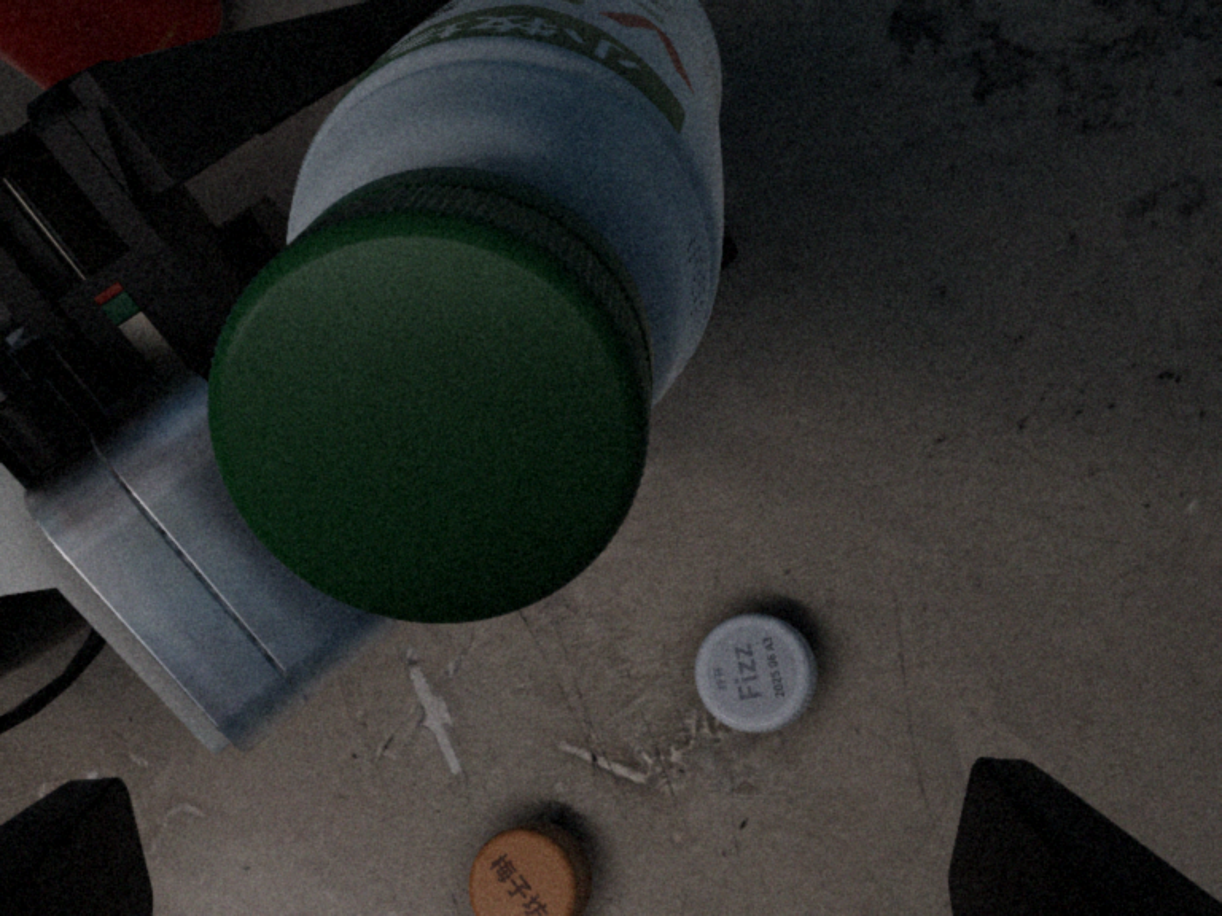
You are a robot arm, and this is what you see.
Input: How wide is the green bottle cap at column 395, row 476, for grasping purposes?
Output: 3.9 centimeters
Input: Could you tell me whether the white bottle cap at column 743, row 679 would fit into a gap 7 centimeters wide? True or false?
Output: true
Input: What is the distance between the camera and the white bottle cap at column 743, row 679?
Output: 31.6 centimeters
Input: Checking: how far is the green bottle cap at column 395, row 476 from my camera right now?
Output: 11.1 centimeters
